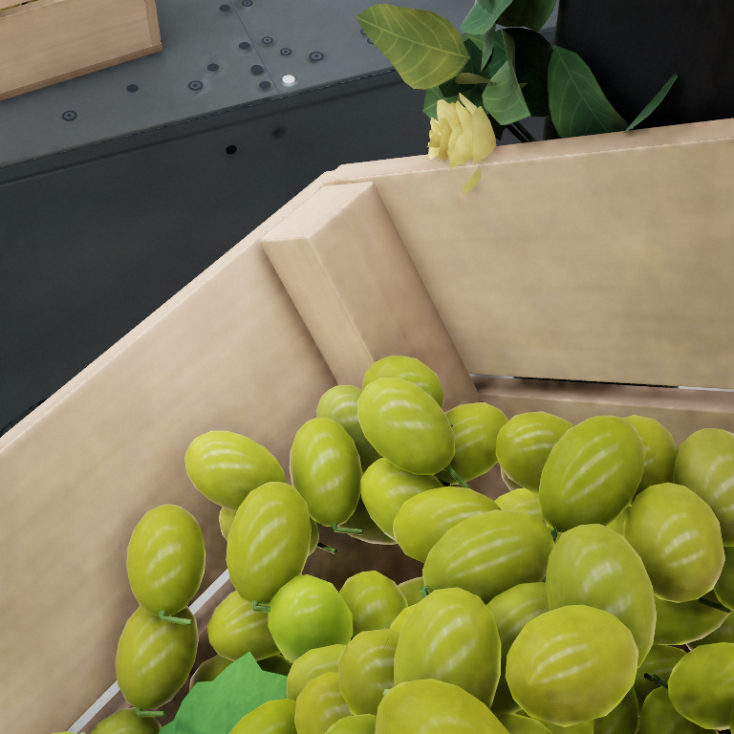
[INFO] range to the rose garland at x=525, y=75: 29.7 cm
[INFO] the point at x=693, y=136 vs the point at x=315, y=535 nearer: the point at x=693, y=136
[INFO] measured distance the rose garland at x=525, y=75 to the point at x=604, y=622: 15.0 cm
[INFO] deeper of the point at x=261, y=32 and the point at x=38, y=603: the point at x=261, y=32
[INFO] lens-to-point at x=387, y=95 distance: 101.0 cm
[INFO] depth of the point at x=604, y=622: 19.2 cm
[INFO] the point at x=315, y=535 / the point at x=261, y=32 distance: 77.0 cm
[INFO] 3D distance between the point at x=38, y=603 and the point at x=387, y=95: 78.0 cm
